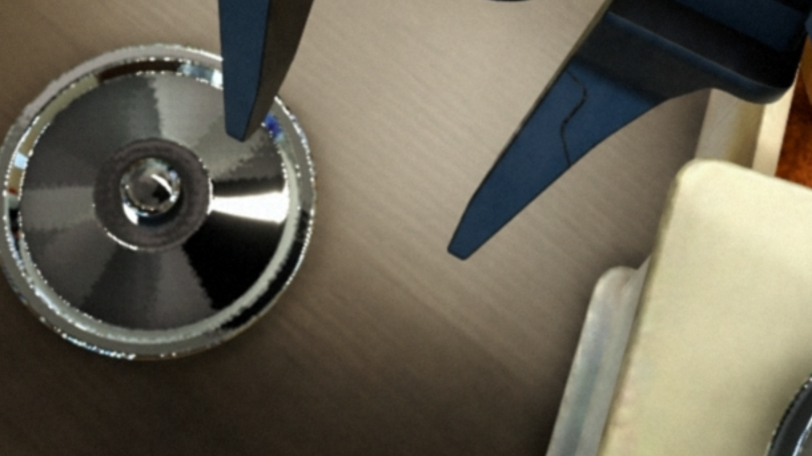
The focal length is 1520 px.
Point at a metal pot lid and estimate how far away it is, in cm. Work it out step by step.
Position in the image: (95, 255)
Edge pixels: (20, 113), (283, 293)
Apparent span = sqrt((283 - 20)**2 + (293 - 113)**2) = 319 px
True span ~ 9.8 cm
Depth = focal length * true span / apparent span = 1520 * 9.8 / 319 = 46.7 cm
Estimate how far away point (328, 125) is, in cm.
46.4
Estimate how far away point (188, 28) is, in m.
0.48
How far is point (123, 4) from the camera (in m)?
0.48
